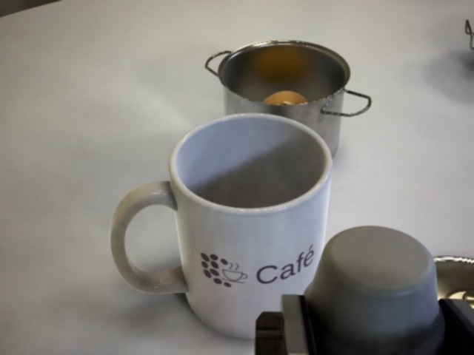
how far ahead along the gripper direction is the white mug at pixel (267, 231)
Roughly is fine.
10 centimetres
